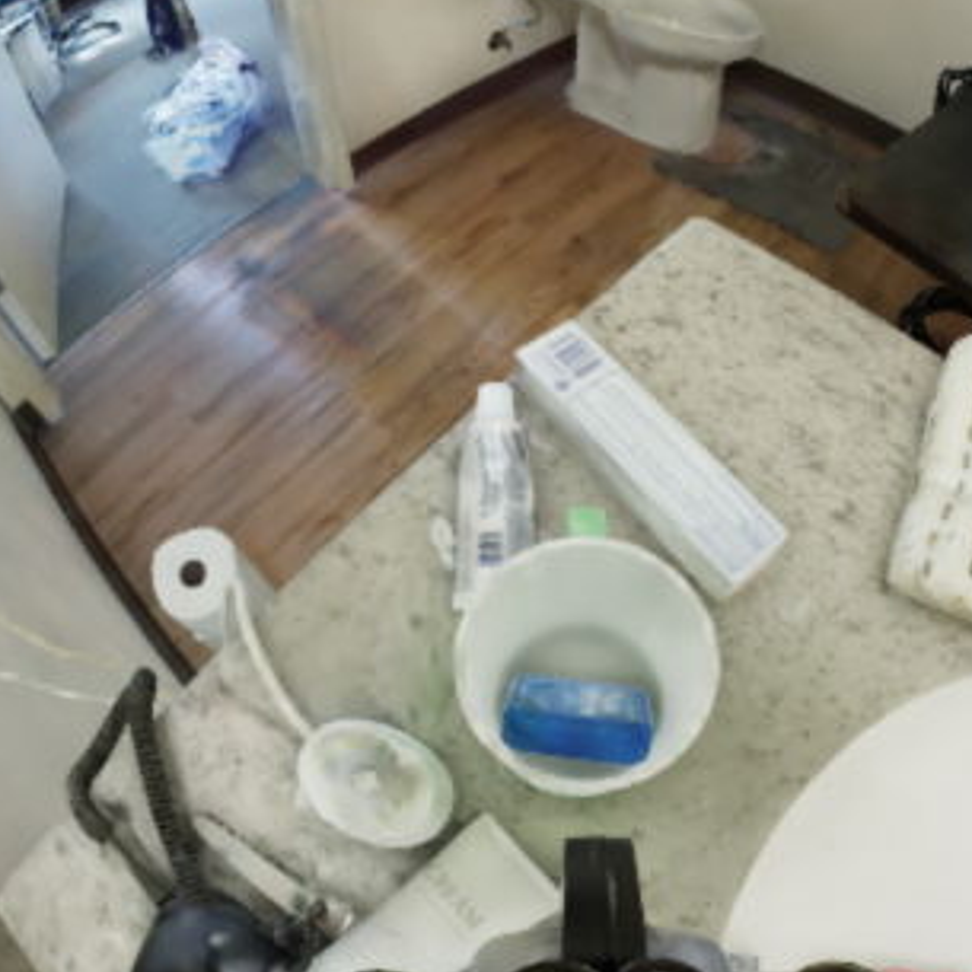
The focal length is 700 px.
1. Move the jaws to point at the white toothpaste box at pixel (x=725, y=508): how far each way? No need to be exact.
right by 0.06 m, then up by 0.06 m
2. Move the jaws to point at the point at (x=677, y=922): how far each way? No need to be exact.
right by 0.03 m, then down by 0.10 m
3. Move the jaws to point at the point at (x=508, y=623): how far each way? No need to be exact.
left by 0.03 m, then up by 0.02 m
